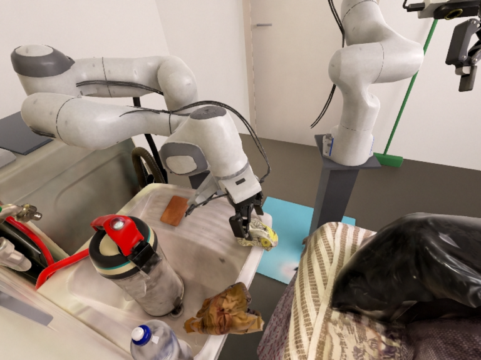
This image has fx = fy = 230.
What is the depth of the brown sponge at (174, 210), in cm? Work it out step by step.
True span ≈ 10.2 cm
Edge pixels: (168, 224), (181, 197)
Apparent span = √((181 - 168)² + (224 - 197)²) = 30 px
Depth = focal length · true span / apparent span = 230 · 10.2 / 30 = 78.2 cm
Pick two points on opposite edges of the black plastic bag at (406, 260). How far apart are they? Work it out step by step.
True span ≈ 24.9 cm
Edge pixels: (406, 215), (406, 323)
Apparent span = 323 - 215 = 108 px
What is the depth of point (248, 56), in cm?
192.5
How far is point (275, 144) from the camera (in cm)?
233.3
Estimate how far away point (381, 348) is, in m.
0.503
